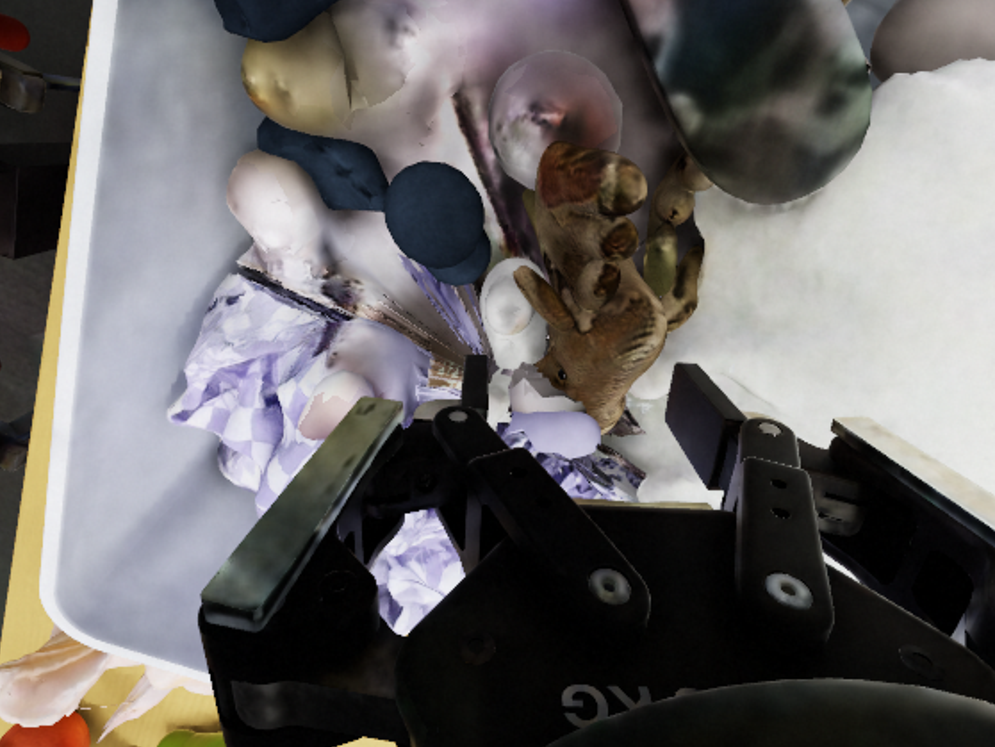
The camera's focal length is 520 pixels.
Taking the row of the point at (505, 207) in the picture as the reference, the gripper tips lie below it.
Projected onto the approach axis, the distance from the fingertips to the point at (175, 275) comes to 4 cm.
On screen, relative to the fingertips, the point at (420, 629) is lower.
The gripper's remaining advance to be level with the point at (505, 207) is 12 cm.
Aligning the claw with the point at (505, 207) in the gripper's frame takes 2 cm to the left and 4 cm up.
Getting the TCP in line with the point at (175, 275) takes 15 cm to the left and 3 cm up.
